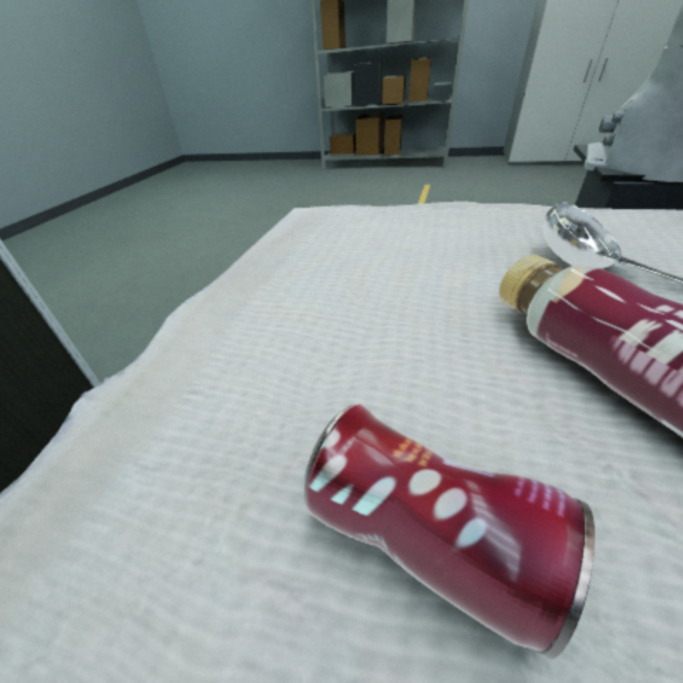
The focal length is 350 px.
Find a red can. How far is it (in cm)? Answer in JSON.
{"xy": [376, 483], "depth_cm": 12.2}
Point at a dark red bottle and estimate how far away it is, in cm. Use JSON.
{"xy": [611, 319], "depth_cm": 18.2}
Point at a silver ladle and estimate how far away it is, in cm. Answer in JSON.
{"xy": [559, 225], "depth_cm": 28.6}
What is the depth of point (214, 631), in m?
0.130
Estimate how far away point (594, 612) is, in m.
0.126
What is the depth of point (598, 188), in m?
0.533
